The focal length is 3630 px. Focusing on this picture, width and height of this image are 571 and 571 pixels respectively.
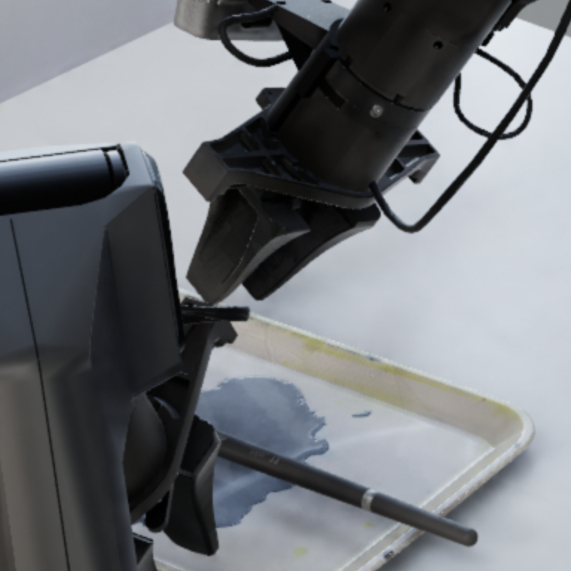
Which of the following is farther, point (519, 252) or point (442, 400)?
point (519, 252)

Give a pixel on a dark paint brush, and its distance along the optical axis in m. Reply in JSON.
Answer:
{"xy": [394, 506], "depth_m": 1.558}

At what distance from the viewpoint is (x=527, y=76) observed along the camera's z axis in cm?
195.3

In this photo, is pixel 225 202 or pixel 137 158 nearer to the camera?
pixel 137 158

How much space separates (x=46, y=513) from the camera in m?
1.027

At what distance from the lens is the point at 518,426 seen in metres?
1.629

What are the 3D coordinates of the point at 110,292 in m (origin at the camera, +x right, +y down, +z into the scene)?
(-0.051, 0.002, 1.065)

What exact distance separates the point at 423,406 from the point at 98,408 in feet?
2.085

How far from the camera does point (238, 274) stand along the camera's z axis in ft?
5.572

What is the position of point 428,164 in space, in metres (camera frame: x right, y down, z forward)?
(0.069, -0.058, 1.750)

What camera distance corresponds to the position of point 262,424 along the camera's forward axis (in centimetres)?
165.6

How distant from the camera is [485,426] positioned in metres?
1.641

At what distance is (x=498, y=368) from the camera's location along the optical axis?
5.555 ft

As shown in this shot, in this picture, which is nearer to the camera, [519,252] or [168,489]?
[168,489]

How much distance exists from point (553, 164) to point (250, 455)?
1.098 ft

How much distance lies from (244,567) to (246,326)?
19.3 centimetres

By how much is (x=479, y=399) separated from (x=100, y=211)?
595 mm

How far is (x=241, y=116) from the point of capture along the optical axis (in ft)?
6.334
